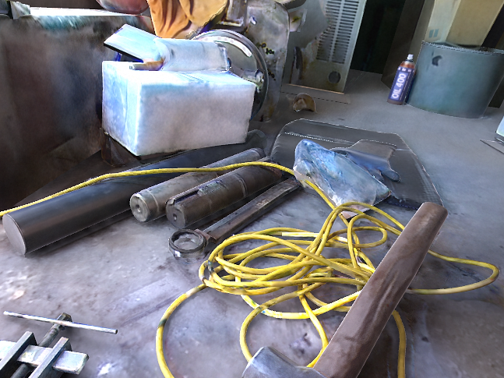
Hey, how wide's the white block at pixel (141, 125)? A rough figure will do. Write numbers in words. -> thirteen centimetres
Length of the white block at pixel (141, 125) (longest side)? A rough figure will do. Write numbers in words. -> twenty-seven centimetres
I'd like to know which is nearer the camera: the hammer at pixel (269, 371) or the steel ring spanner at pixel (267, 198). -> the hammer
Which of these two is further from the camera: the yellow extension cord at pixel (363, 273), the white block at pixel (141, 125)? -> the white block
